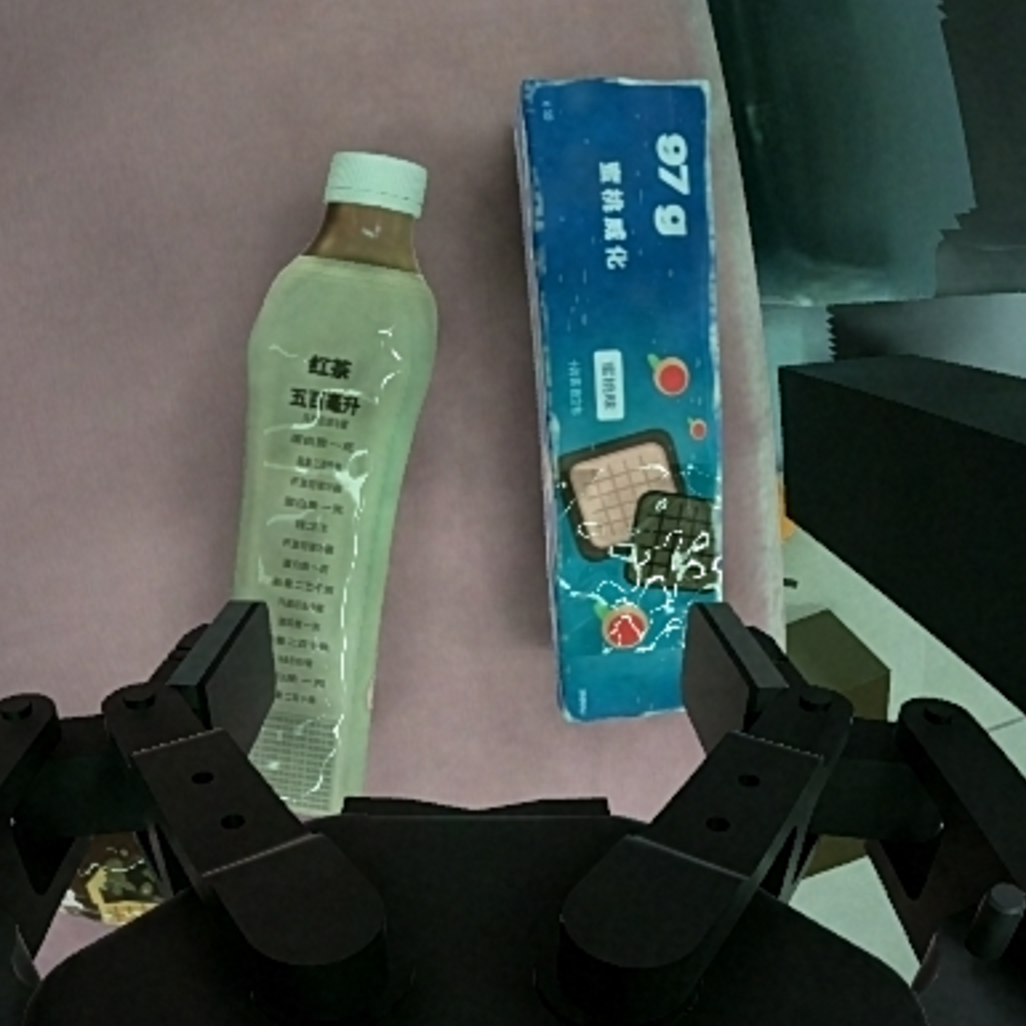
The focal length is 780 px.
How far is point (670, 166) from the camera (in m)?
0.21
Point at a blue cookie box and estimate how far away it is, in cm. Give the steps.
Pixel: (603, 539)
Opposite edges: (538, 400), (719, 394)
Size in the image = sqrt((719 - 538)^2 + (400 - 394)^2) = 181 px
Real size ≈ 5.7 cm
Distance = focal length * real size / size in the image = 780 * 5.7 / 181 = 24.6 cm
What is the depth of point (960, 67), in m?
0.30
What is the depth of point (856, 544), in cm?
54.2
